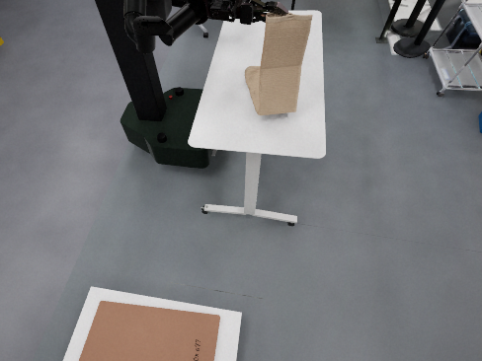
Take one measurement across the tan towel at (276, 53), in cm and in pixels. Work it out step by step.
Real span ≈ 40.2 cm
Opposite edges: (266, 115), (283, 13)
Span in pixels = √((283 − 266)² + (115 − 13)²) = 103 px
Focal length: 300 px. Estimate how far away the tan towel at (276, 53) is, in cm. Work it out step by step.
Depth = focal length × real span ÷ span in pixels = 300 × 40.2 ÷ 103 = 117.1 cm
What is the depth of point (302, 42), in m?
1.146
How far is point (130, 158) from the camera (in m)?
2.376
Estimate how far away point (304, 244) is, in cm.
184.7
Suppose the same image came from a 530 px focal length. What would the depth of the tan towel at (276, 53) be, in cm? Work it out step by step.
Depth = focal length × real span ÷ span in pixels = 530 × 40.2 ÷ 103 = 206.9 cm
